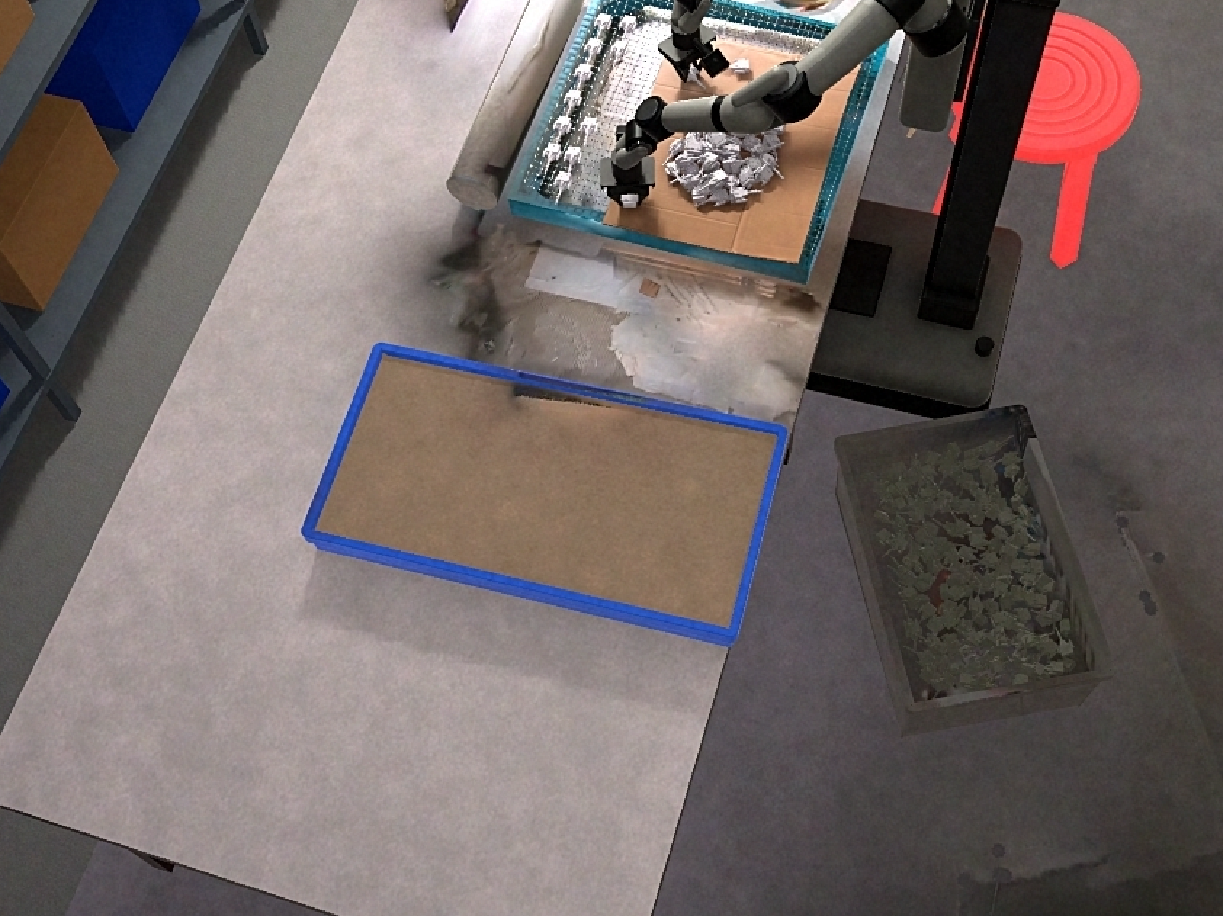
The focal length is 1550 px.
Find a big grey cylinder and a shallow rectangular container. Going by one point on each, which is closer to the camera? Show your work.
Big grey cylinder: at (530, 64), depth ≈ 314.1 cm
Shallow rectangular container: at (466, 472), depth ≈ 275.5 cm
Comparison: 275.5 < 314.1
Closer: shallow rectangular container
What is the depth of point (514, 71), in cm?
312.8
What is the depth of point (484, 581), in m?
2.652
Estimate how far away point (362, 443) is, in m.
2.801
